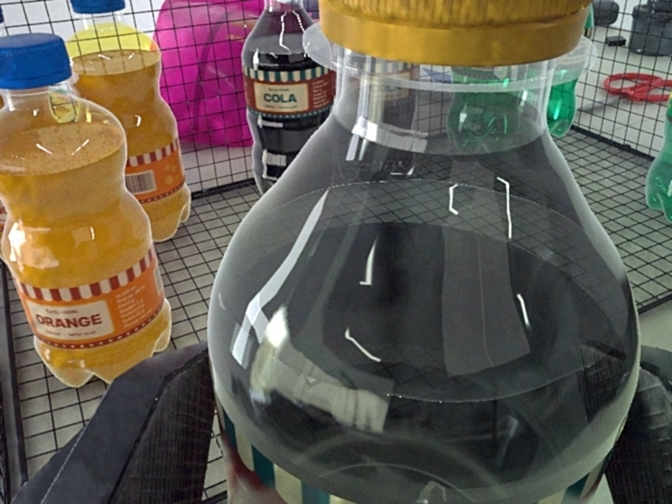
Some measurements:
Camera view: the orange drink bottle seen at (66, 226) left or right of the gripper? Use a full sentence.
In this image, the orange drink bottle seen at (66, 226) sits on the gripper's left.

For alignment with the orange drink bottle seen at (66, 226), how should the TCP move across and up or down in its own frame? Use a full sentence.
To line the gripper up with the orange drink bottle seen at (66, 226) in its own frame, it should move 0.122 meters to the left and 0.032 meters down.

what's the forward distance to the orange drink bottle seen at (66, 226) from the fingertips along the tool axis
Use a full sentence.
The approach depth from the fingertips to the orange drink bottle seen at (66, 226) is about 0.128 meters.

